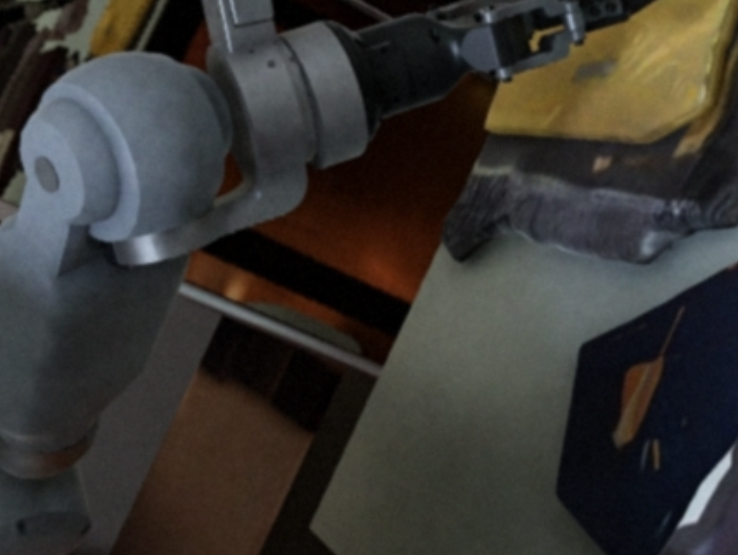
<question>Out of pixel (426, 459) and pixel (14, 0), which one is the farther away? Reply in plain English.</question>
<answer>The more distant is pixel (14, 0).</answer>
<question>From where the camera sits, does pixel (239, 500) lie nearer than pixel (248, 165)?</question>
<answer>No</answer>
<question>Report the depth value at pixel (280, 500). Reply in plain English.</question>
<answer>Around 6 feet.</answer>
